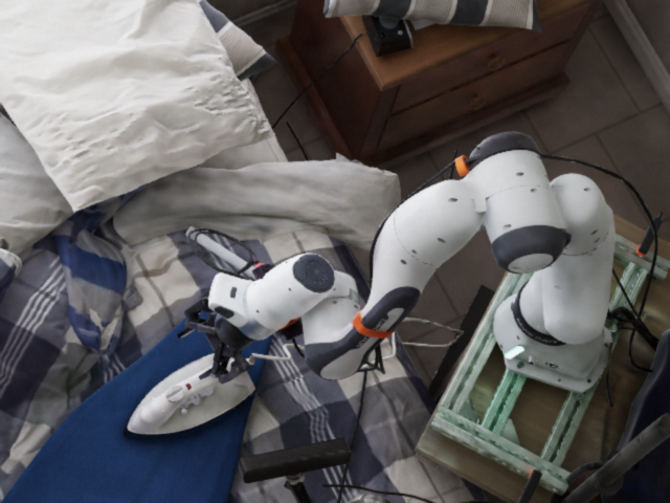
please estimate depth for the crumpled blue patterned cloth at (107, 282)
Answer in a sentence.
The camera's distance to the crumpled blue patterned cloth at (107, 282) comes out to 3.03 m.
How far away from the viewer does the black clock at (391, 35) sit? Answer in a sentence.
From the viewpoint of this photo, the black clock at (391, 35) is 3.34 m away.
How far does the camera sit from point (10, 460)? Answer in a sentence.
Relative to the camera, point (10, 460) sits at a depth of 2.92 m.
